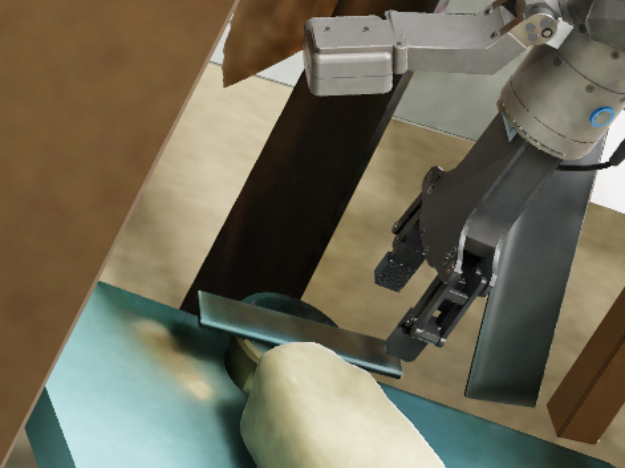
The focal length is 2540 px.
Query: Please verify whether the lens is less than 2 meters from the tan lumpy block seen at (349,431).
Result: Yes.
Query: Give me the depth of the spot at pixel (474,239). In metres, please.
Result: 1.35 meters.
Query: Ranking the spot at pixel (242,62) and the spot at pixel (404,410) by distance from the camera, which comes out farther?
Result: The spot at pixel (242,62).
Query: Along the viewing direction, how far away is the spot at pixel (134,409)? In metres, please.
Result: 1.36 meters.
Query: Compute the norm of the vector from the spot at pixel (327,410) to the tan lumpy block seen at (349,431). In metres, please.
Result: 0.02 meters.
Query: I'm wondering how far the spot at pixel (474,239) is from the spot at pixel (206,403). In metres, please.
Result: 0.18 meters.
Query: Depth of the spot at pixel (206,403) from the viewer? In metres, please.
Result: 1.39 meters.
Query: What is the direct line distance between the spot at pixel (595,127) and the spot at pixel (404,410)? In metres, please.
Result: 0.24 meters.
